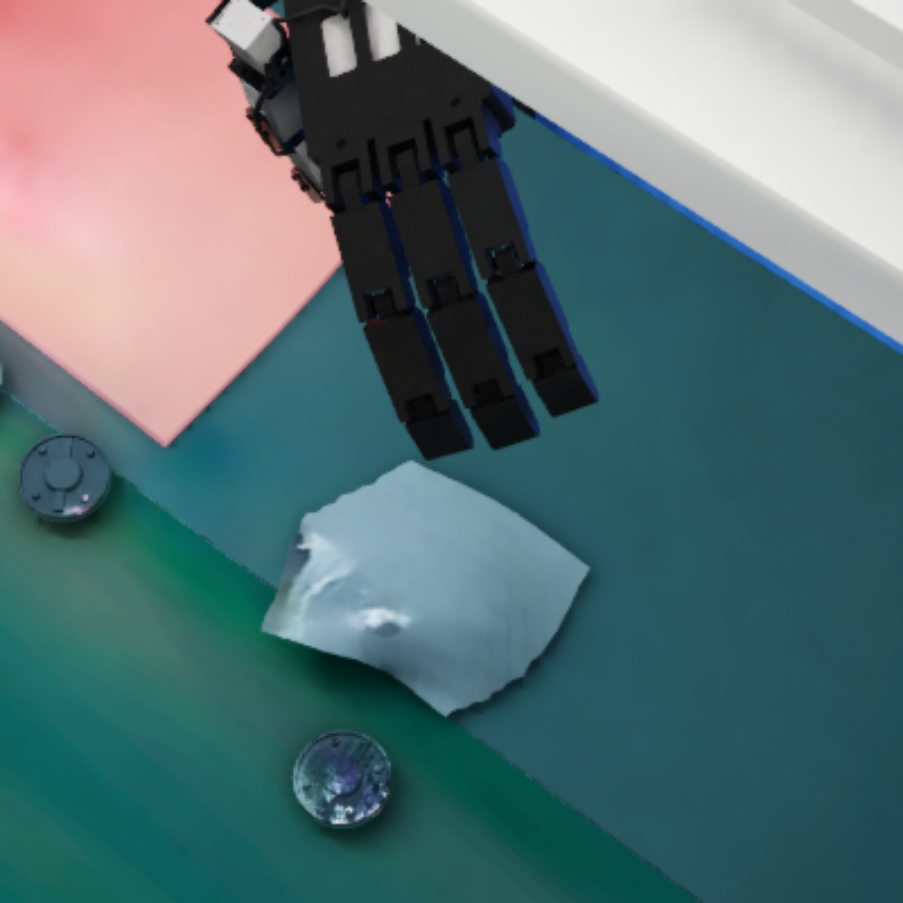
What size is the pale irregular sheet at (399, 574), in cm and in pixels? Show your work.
Actual span: about 20.4 cm
Edges: (300, 528), (548, 644)
Span in pixels = sqrt((548 - 300)^2 + (644 - 528)^2) = 274 px
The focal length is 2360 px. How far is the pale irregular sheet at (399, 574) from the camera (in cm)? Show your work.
Distance = focal length * actual span / span in pixels = 2360 * 20.4 / 274 = 175.7 cm
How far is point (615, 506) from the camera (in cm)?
176.4
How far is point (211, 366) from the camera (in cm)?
181.9
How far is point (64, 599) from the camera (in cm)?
175.0
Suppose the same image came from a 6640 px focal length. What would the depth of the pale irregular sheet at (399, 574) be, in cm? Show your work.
Distance = focal length * actual span / span in pixels = 6640 * 20.4 / 274 = 494.4 cm
